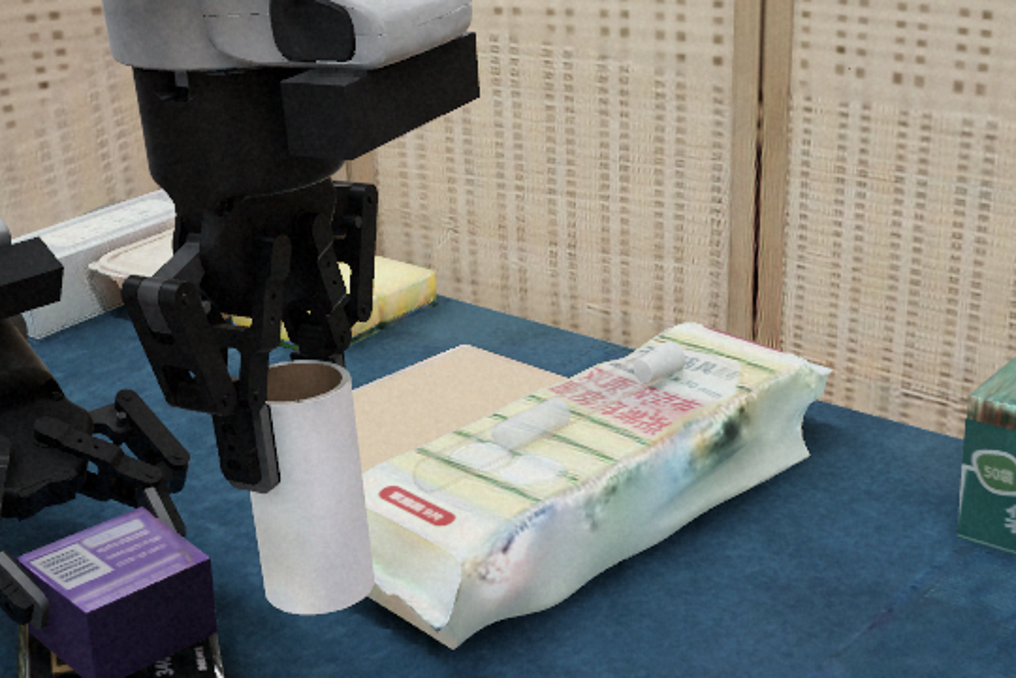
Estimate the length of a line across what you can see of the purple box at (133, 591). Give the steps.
True size ≈ 9.8 cm
Opposite edges: (30, 633), (210, 560)
Size in pixels = √((210 − 30)² + (633 − 560)²) = 194 px
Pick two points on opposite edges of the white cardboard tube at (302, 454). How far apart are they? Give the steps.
True size ≈ 10.6 cm
Opposite edges: (291, 361), (321, 613)
Size in pixels = √((321 − 291)² + (613 − 361)²) = 254 px
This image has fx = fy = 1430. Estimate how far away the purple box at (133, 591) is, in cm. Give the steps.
Depth = focal length × true size / size in pixels = 1430 × 9.8 / 194 = 72.2 cm
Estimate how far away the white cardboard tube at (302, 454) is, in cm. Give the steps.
Depth = focal length × true size / size in pixels = 1430 × 10.6 / 254 = 59.7 cm
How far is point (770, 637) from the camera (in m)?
0.78
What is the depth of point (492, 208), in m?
1.61
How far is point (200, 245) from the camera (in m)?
0.52
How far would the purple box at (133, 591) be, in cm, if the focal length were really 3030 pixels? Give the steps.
Depth = focal length × true size / size in pixels = 3030 × 9.8 / 194 = 153.1 cm
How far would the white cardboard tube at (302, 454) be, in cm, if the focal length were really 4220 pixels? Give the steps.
Depth = focal length × true size / size in pixels = 4220 × 10.6 / 254 = 176.1 cm
